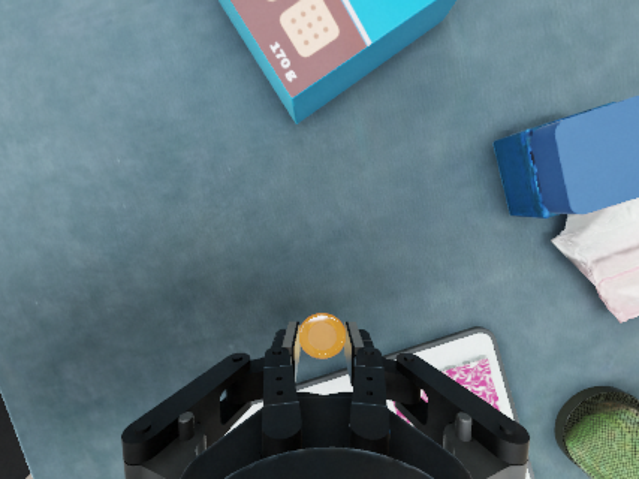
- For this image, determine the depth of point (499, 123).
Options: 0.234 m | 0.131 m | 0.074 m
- 0.234 m
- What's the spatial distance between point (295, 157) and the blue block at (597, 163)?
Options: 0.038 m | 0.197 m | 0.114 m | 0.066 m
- 0.197 m
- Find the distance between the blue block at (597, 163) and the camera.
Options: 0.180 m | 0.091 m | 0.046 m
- 0.180 m
